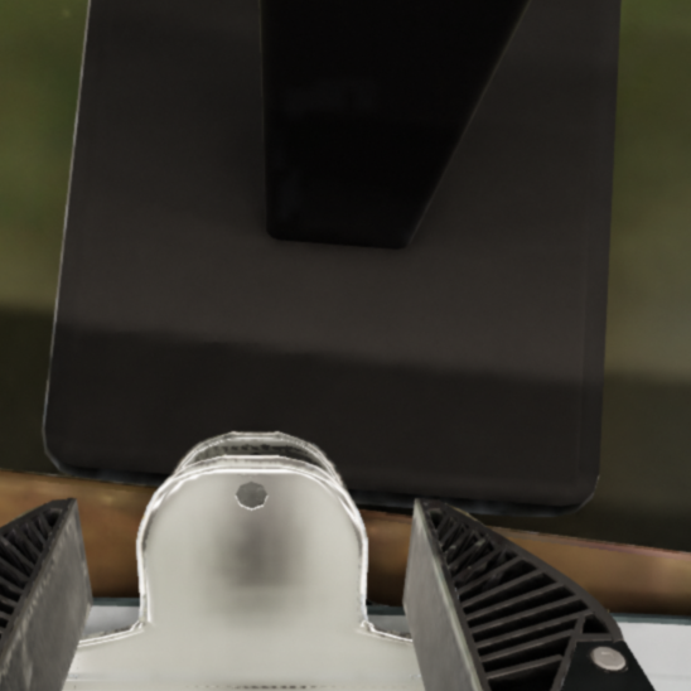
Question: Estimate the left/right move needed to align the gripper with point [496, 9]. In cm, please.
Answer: right: 12.5 cm

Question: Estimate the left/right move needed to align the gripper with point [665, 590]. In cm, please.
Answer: right: 10.4 cm

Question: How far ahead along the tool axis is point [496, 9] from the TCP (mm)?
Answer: 330 mm

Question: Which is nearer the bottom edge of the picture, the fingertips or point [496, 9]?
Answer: the fingertips

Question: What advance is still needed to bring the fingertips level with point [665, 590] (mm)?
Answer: 17 mm

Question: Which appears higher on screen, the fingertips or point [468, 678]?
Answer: the fingertips

